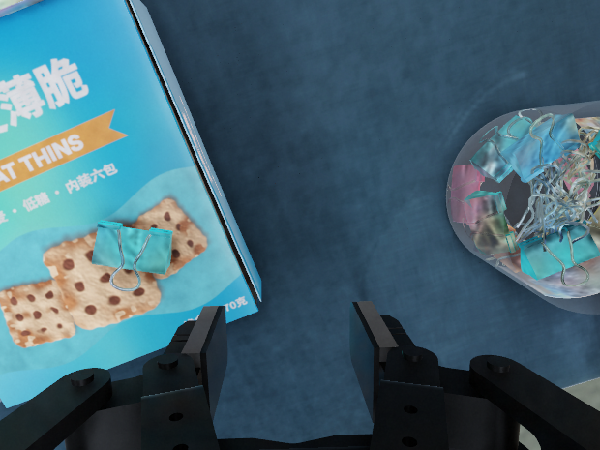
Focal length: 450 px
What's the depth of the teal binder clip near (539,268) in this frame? 223 mm
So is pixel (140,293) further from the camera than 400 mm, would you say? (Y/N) N
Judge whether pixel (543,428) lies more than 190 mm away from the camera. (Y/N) N
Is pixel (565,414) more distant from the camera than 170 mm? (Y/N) N
